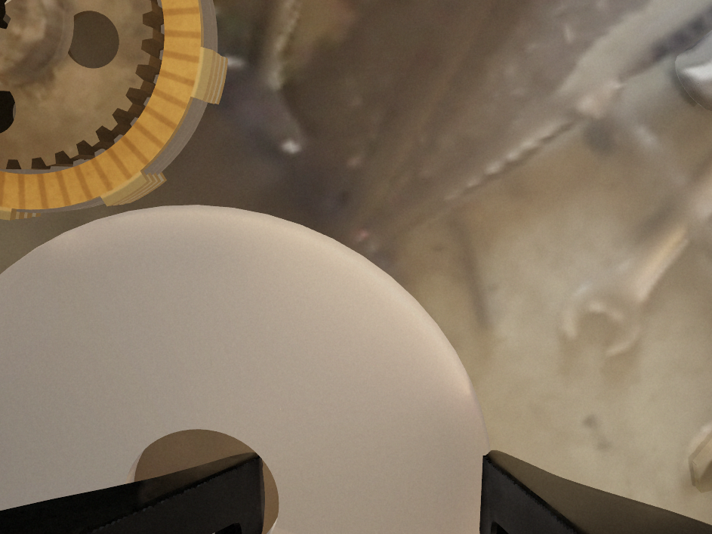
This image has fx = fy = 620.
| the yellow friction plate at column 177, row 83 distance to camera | 19.9 centimeters |
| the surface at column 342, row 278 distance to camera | 12.0 centimeters |
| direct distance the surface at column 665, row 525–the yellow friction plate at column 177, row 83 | 18.2 centimeters |
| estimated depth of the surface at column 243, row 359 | 12.4 centimeters |
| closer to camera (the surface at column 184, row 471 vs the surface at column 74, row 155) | the surface at column 184, row 471 |
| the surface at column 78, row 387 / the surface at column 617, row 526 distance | 10.4 centimeters |
